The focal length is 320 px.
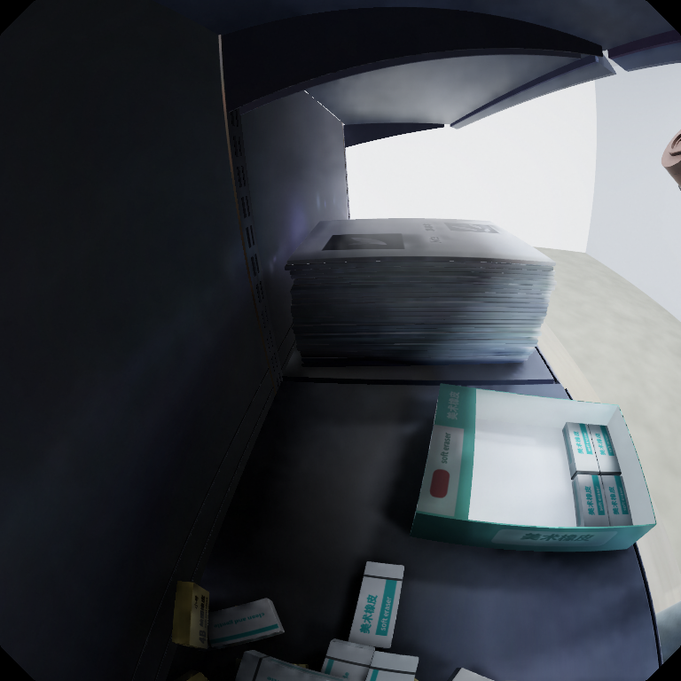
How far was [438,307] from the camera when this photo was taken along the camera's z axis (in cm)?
26.3

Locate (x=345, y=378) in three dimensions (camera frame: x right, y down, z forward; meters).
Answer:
(0.005, 0.037, 0.307)

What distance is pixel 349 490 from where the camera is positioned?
0.203 metres

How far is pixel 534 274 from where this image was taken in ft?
0.790

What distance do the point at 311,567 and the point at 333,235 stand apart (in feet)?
0.997

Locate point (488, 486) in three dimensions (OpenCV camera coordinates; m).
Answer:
(0.103, 0.102, 0.187)

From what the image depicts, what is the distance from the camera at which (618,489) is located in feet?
0.477

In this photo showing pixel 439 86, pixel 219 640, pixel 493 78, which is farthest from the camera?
pixel 439 86

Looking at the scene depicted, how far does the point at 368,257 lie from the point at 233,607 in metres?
0.263

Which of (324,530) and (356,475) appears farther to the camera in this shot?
(356,475)

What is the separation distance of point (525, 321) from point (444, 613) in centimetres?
24.8

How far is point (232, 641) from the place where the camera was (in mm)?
105

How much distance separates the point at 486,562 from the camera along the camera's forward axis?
144mm

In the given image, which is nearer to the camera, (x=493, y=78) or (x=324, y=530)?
(x=324, y=530)

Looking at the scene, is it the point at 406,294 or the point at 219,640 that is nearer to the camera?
the point at 219,640

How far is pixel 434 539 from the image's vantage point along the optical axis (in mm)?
162

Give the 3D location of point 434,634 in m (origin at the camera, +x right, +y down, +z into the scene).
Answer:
(0.050, 0.158, 0.112)

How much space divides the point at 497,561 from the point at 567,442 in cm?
11.6

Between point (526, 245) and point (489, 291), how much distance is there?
8.8 centimetres

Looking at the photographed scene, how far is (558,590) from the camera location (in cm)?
11.4

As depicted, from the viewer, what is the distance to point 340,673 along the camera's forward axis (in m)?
0.088

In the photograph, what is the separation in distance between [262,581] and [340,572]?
0.156 ft

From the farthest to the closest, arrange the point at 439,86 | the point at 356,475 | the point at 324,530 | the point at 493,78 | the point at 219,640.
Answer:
1. the point at 439,86
2. the point at 493,78
3. the point at 356,475
4. the point at 324,530
5. the point at 219,640
